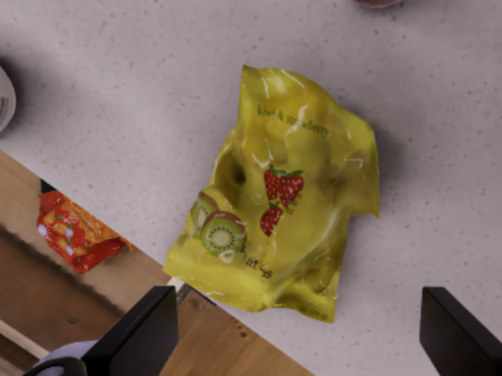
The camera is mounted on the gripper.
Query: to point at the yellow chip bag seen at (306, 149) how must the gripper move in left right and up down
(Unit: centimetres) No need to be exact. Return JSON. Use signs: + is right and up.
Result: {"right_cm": 0, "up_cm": 5}
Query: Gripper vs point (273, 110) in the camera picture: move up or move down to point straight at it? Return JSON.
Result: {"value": "up"}
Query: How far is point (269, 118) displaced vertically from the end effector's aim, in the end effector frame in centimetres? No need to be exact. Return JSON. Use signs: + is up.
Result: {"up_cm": 7}
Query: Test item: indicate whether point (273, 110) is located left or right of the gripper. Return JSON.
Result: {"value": "left"}
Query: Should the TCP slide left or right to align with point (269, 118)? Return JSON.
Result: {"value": "left"}
